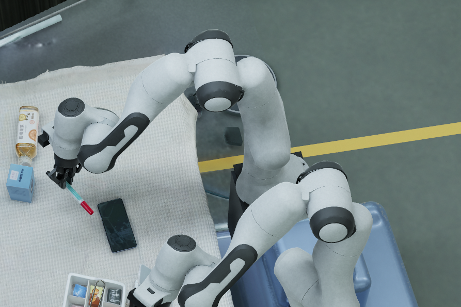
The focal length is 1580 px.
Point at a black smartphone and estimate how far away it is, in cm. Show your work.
Position in the image: (115, 215)
Opposite edges: (104, 229), (129, 221)
Size in pixels = sqrt((129 - 104)^2 + (229 - 221)^2) = 26 px
Physical size: about 7.4 cm
Depth = focal length * physical size / size in pixels = 1580 * 7.4 / 26 = 449.7 cm
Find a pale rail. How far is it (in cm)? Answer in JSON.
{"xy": [33, 27], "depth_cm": 568.4}
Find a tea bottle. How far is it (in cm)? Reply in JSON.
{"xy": [26, 149], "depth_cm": 456.7}
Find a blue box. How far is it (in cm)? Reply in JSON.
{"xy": [24, 175], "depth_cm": 449.5}
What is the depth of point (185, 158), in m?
4.604
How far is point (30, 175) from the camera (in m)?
4.496
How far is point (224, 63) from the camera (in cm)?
395.0
